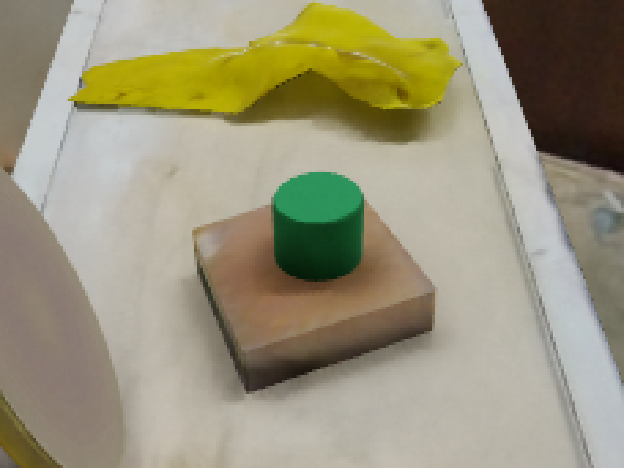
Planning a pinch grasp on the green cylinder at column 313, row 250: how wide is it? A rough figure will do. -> 1 inch
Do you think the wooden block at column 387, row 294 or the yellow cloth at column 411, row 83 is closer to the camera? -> the wooden block
